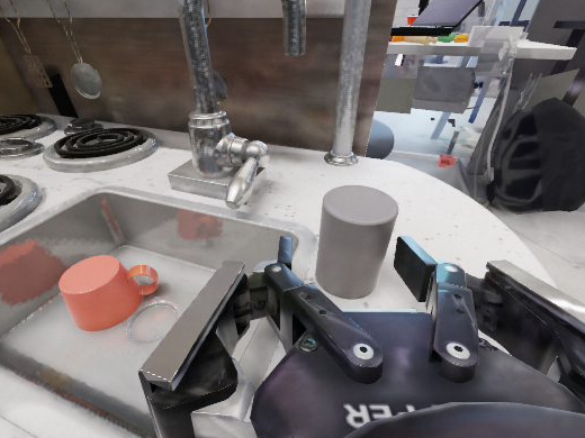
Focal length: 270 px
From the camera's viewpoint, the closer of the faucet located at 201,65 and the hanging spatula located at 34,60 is the faucet.
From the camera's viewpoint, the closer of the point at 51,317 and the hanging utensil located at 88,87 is the point at 51,317.
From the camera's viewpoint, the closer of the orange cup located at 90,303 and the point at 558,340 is the point at 558,340.
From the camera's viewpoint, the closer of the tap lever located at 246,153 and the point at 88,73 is the tap lever located at 246,153.
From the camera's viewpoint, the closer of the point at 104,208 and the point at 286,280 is the point at 286,280.
